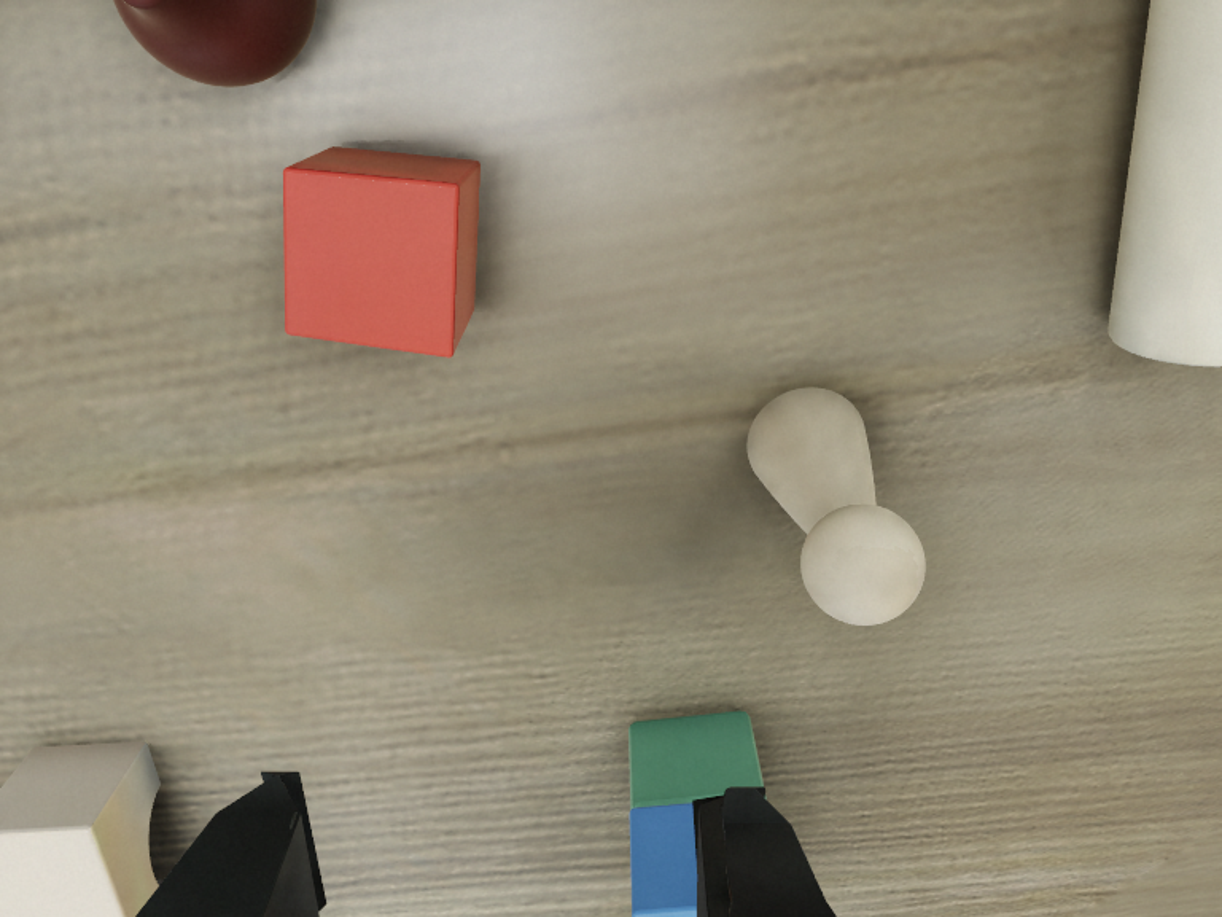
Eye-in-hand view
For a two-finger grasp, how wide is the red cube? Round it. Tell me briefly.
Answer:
Something like 4 cm.
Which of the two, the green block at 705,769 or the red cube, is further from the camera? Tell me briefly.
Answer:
It would be the green block.
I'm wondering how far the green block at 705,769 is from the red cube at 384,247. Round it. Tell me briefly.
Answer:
Roughly 13 cm.
